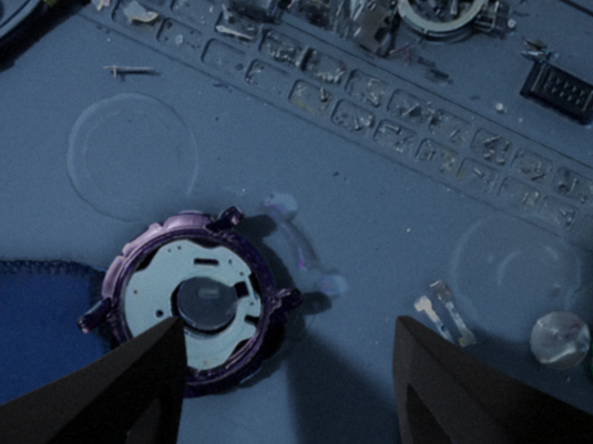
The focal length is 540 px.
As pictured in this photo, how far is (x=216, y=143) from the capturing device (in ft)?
0.559

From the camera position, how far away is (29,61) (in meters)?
0.166

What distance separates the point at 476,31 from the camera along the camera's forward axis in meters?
0.171

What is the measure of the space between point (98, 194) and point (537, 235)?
14.2 cm

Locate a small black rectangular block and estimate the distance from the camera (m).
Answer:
(540, 88), 0.170 m

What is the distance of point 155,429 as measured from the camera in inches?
3.95

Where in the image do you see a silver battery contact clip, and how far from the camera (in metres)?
(422, 305), 0.174 metres

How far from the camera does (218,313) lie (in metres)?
0.162

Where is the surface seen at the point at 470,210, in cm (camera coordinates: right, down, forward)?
(5.6, -0.4, 17.6)

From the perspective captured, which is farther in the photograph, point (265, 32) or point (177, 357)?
point (265, 32)

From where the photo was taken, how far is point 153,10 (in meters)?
0.166

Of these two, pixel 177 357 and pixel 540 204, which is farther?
pixel 540 204

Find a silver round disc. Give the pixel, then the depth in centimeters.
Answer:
(552, 332), 17.7 centimeters

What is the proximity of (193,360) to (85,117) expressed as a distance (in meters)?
0.081

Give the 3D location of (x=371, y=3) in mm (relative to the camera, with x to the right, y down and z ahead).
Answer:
(23, -66, 163)

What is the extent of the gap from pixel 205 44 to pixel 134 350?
108 mm

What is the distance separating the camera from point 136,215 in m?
0.171

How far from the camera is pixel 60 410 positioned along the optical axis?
6.5cm
